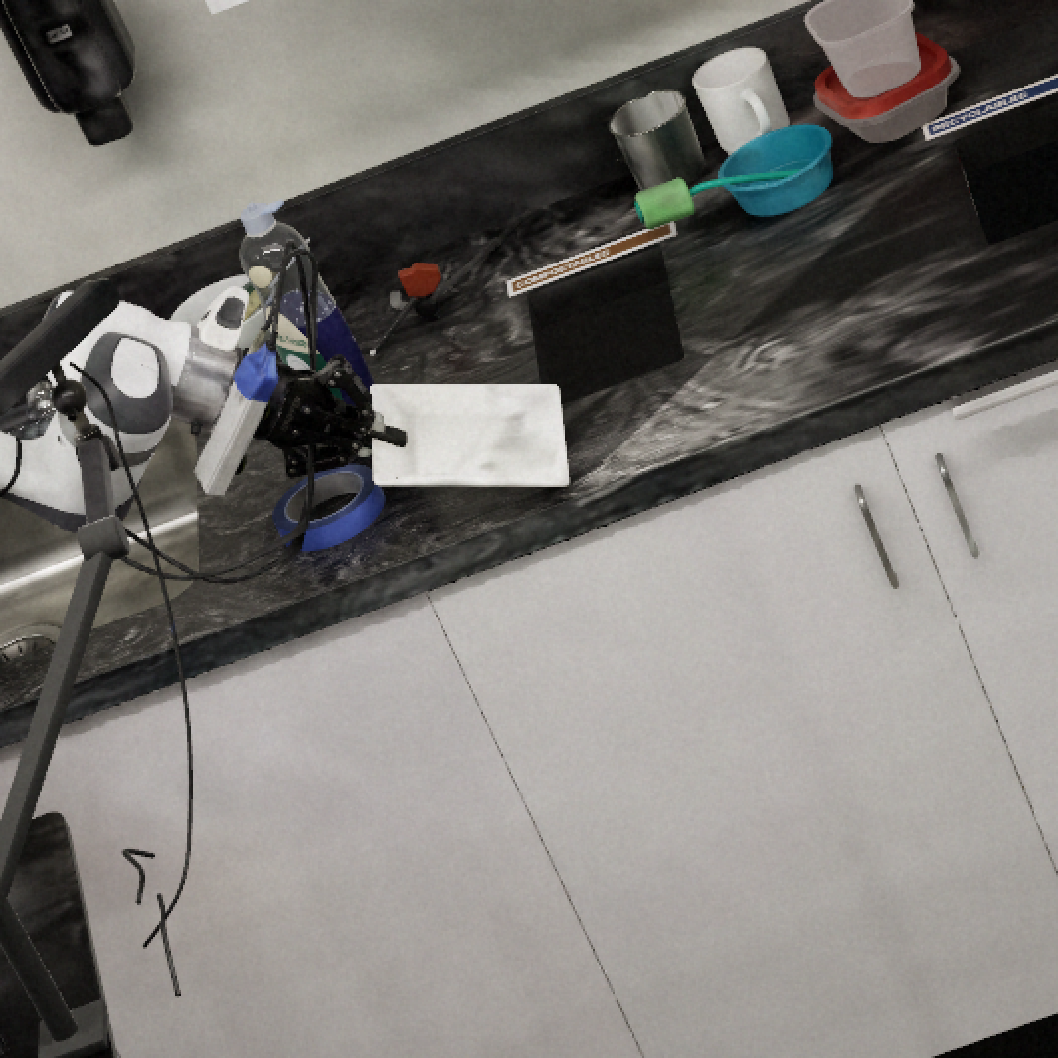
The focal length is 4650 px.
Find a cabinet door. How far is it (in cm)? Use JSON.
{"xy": [778, 850], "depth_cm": 454.4}
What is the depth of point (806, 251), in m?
4.531
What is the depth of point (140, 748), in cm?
442.4
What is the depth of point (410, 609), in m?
4.368
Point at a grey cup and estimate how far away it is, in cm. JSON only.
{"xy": [641, 128], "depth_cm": 477.2}
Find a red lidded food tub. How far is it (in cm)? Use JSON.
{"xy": [919, 98], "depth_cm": 460.9}
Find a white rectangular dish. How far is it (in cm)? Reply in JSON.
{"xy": [516, 434], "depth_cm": 438.3}
